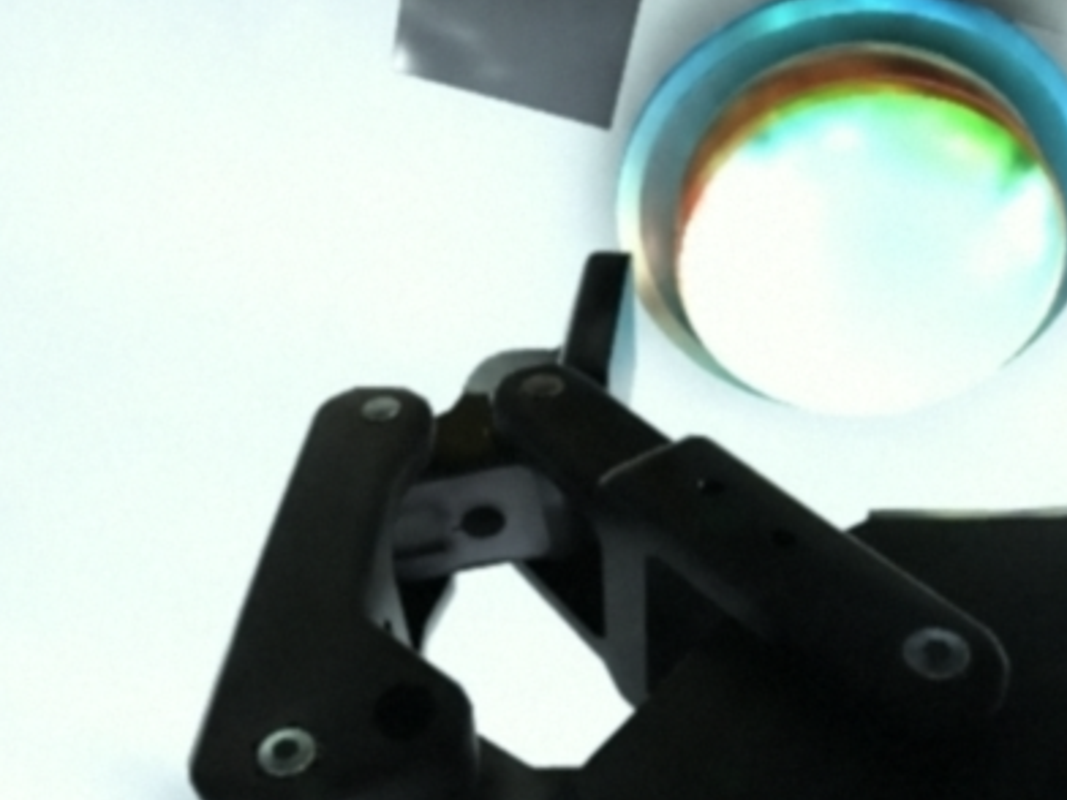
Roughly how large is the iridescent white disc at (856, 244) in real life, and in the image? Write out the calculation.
Real size ≈ 7.1 cm
Edges: (675, 244), (1066, 244)
Size in the image = 1066 − 675 = 391 px
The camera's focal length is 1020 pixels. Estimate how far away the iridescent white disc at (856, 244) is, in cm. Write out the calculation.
Depth = focal length × real size ÷ size in the image = 1020 × 7.1 ÷ 391 = 18.5 cm
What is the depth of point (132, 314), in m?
0.235
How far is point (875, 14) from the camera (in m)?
0.174
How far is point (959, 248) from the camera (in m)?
0.176
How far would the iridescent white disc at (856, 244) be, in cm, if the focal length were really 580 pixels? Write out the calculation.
Depth = focal length × real size ÷ size in the image = 580 × 7.1 ÷ 391 = 10.5 cm
